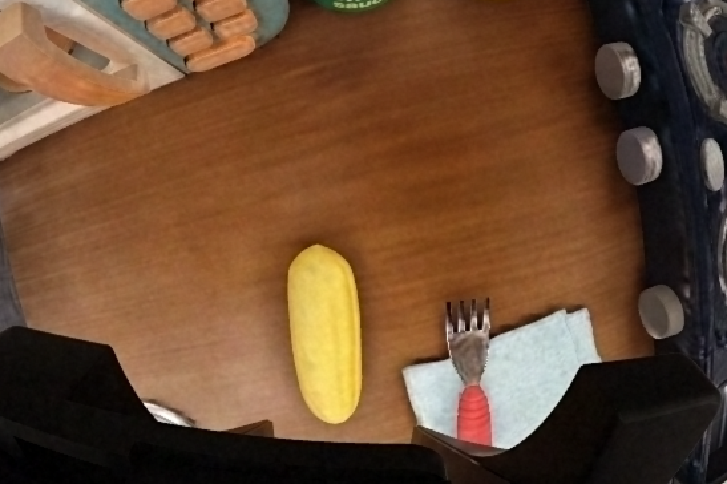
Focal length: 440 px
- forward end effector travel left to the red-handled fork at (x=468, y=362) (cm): 7
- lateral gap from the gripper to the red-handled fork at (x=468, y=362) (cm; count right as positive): 6
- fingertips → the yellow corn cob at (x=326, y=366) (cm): 5
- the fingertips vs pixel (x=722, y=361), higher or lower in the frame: lower
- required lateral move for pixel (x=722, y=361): right
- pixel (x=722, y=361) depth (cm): 17
